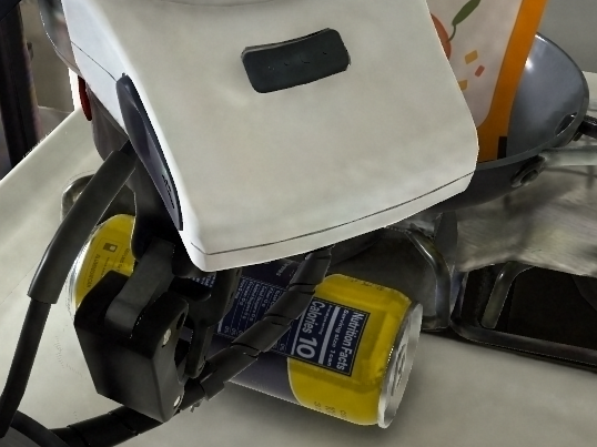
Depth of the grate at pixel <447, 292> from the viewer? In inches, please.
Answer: 16.8
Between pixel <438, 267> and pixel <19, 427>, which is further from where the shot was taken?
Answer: pixel <438, 267>
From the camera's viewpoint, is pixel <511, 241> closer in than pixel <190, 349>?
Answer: No
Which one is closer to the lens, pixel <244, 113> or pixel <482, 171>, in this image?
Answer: pixel <244, 113>
